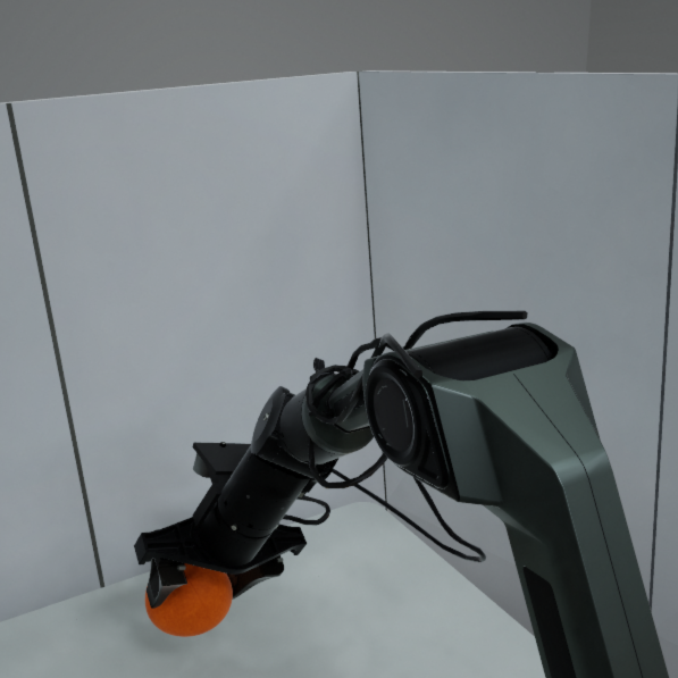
Input: Please tell me whether point (672, 212) or point (308, 588) is farther from the camera.
Output: point (308, 588)
Input: Please tell me whether point (409, 453) or point (351, 161) is farther from the camera.
Output: point (351, 161)
Input: For this image, determine the depth of point (176, 91). [metres] Leave out the unit.
Output: 0.891
Input: is the camera less than 2.3 m away from point (51, 589)
Answer yes or no.
Output: yes
Input: Where along the depth axis is point (57, 321), counting from the camera? [metres] Leave out the unit.
Output: 0.875
Input: How distant is point (409, 453) from point (308, 588)? [metres] Leave out the unit.
Output: 0.584
